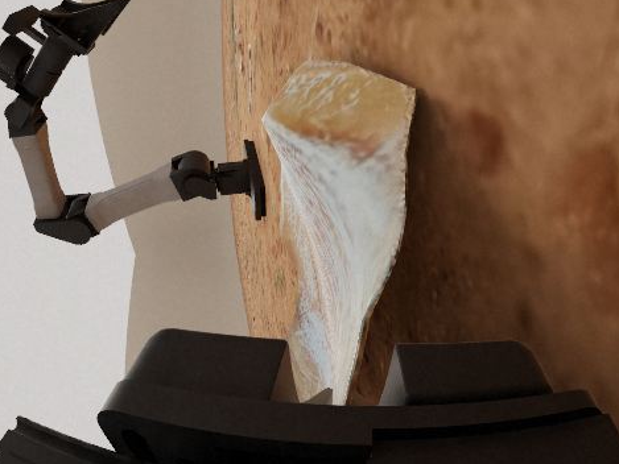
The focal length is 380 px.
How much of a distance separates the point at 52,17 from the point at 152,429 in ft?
1.972

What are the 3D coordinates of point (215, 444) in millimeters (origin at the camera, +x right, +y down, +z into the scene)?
(-10, 22, 35)

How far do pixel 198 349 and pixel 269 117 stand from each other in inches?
6.09

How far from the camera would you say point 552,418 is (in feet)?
0.106

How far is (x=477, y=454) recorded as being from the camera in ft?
0.101

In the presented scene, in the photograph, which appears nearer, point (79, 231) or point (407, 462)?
point (407, 462)

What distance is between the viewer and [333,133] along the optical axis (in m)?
0.141

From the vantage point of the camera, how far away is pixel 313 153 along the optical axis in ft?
0.472

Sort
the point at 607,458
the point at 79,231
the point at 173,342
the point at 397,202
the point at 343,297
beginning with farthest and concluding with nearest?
the point at 79,231 → the point at 343,297 → the point at 397,202 → the point at 173,342 → the point at 607,458

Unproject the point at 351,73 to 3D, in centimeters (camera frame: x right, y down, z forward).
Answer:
(1.7, -6.7, 15.0)

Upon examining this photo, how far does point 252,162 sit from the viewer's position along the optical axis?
0.698 metres

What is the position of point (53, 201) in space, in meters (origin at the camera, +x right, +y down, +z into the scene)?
(-0.490, -0.053, 0.609)

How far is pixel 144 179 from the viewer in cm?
65.9

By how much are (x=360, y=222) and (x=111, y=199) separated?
0.669 meters

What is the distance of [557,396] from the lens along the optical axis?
3.4 cm

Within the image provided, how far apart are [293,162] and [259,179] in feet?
1.666

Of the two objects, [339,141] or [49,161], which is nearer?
[339,141]

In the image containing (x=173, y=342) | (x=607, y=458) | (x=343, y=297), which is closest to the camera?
(x=607, y=458)

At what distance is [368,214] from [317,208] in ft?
0.148

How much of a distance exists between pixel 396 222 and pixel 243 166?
0.627 m

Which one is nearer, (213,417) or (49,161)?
(213,417)

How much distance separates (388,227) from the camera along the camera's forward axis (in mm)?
94

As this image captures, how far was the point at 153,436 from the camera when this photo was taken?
0.117 feet
